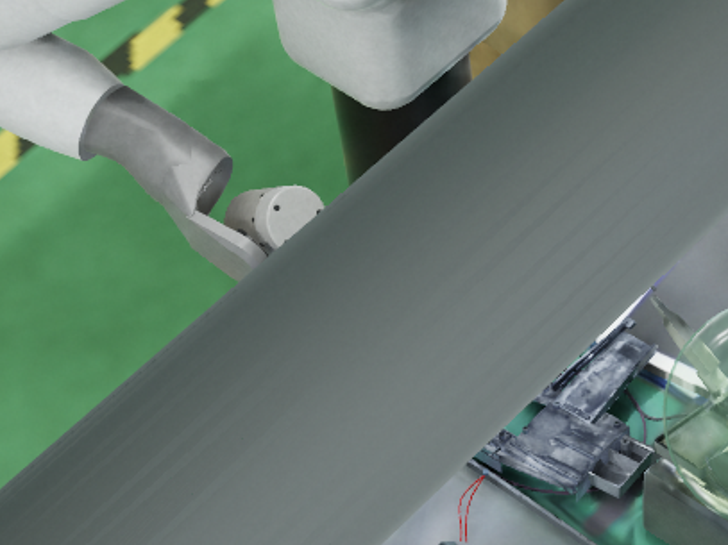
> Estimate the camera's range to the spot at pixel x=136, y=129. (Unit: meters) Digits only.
2.324
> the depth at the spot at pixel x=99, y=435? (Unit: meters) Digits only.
1.084
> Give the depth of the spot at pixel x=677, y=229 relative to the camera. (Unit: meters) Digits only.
1.185
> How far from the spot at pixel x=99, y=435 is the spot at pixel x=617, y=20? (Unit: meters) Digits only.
0.292
